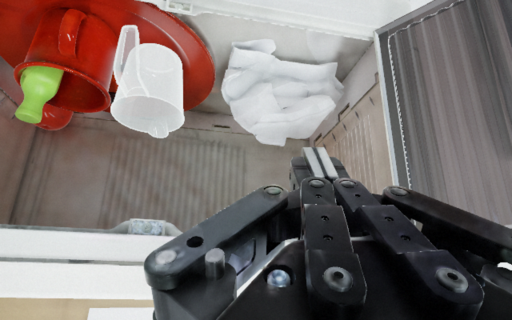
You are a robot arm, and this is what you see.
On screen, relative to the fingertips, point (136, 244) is lower.
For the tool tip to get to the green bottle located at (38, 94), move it 23.5cm left, 0.2cm up and 16.4cm forward.
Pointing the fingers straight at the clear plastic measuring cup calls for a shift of 13.9cm left and 0.6cm up.
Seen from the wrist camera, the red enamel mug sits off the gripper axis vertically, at 4.2cm up.
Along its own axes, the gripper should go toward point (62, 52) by 20.4cm left and 4.1cm up.
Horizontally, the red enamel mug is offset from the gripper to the left.
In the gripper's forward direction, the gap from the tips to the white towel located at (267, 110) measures 21.5cm.
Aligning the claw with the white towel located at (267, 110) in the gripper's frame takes 0.7cm left and 3.0cm down.
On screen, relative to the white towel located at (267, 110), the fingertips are lower.
